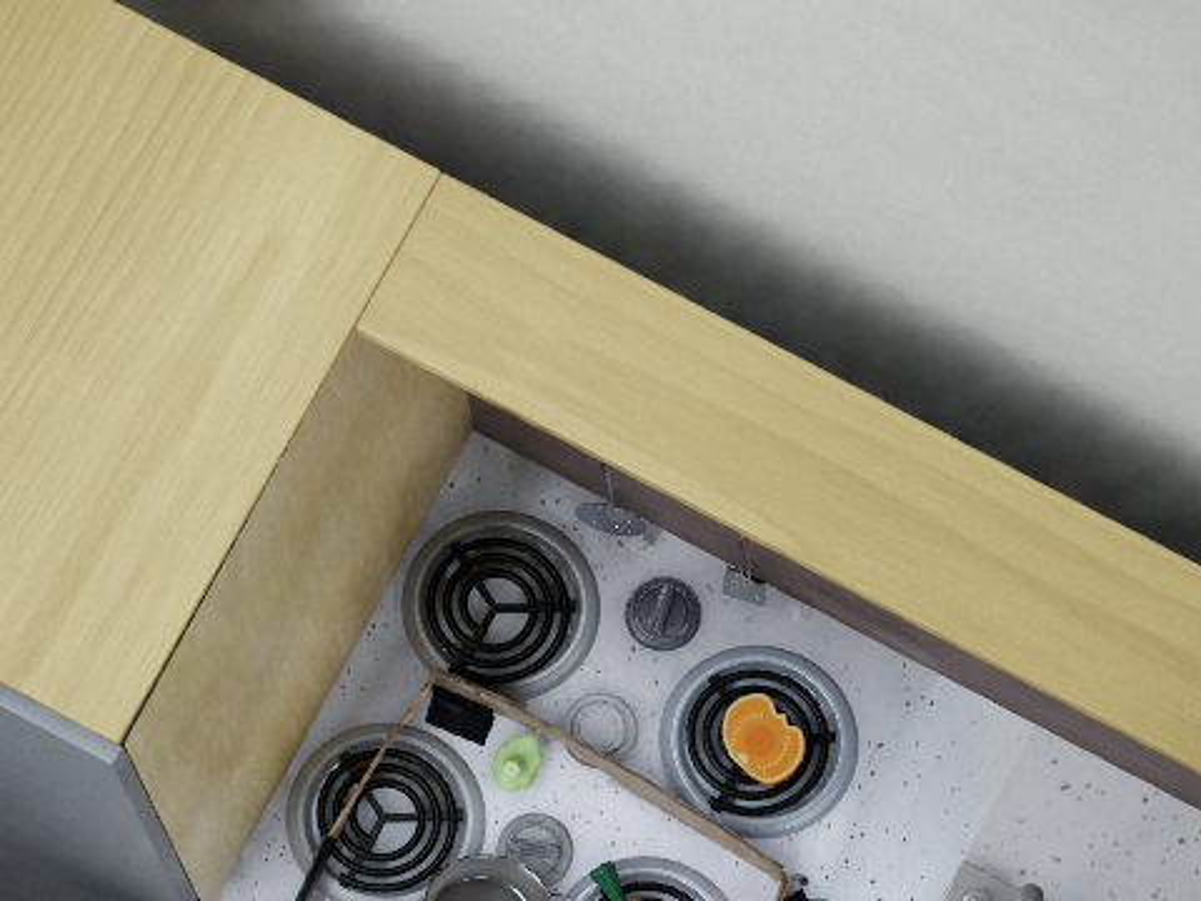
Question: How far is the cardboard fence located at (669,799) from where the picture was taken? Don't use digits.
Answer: Four hundred forty-one centimetres

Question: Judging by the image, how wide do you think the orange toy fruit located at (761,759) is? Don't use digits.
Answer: Seven centimetres

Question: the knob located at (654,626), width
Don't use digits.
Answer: Five centimetres

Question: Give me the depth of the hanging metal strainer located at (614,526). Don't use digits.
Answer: Four hundred forty-six centimetres

